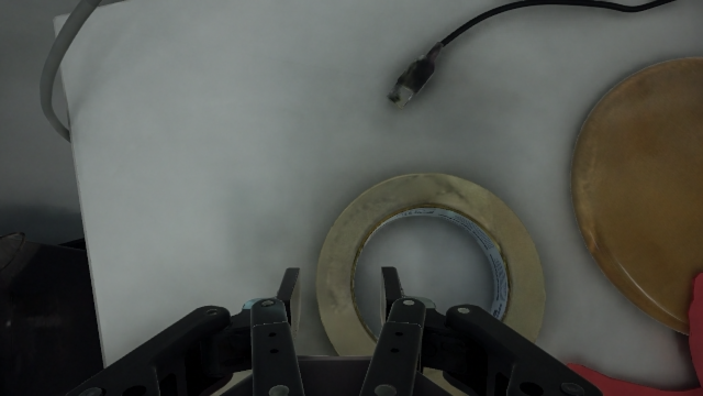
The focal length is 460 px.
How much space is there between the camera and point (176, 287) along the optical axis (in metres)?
0.255

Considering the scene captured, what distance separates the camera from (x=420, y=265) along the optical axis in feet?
0.849

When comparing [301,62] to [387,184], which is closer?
[387,184]

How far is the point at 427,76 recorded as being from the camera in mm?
272

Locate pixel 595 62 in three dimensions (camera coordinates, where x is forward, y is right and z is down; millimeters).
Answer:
(285, 151, -84)

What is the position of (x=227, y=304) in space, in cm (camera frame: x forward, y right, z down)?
(25.4, -6.8, 5.8)

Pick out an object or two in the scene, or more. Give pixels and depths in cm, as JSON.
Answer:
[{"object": "cream tape roll", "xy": [344, 333], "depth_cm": 22.8}]

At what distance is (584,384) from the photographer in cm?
11.9

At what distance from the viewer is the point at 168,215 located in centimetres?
26.4

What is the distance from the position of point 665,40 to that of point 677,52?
1.0 centimetres

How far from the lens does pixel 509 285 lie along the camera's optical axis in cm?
23.3

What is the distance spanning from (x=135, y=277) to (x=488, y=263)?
0.197 m

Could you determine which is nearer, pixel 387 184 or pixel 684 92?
pixel 387 184

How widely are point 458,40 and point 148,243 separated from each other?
0.725 feet

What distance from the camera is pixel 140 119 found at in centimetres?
27.5

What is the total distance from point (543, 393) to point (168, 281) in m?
0.205

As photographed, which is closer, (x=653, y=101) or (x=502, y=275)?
(x=502, y=275)

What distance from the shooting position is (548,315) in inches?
9.98
